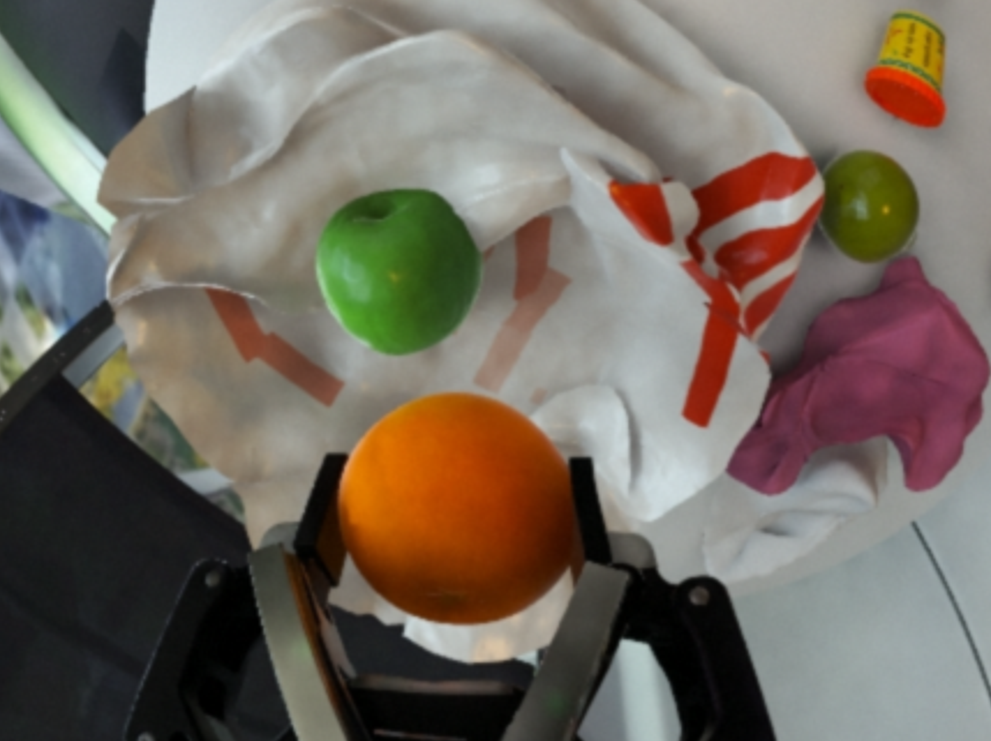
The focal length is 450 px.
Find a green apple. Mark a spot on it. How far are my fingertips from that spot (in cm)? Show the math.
Where the fingertips would meet: at (460, 461), depth ~ 14.2 cm
Green apple: at (421, 259), depth ~ 17.0 cm
Forward = object depth - fingertip depth = 17.0 - 14.2 = 2.8 cm
Right of the fingertips ~ -1.8 cm
Down from the fingertips ~ -7.2 cm
Distance = sqrt(forward**2 + right**2 + down**2) = sqrt(2.8**2 + (-1.8)**2 + (-7.2)**2) = 7.9 cm
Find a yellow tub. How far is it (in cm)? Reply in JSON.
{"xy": [908, 58], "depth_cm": 12.5}
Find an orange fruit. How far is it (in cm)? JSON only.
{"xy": [423, 497], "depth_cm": 10.3}
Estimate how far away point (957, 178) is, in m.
0.185
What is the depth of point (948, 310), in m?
0.195
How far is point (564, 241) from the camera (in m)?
0.220
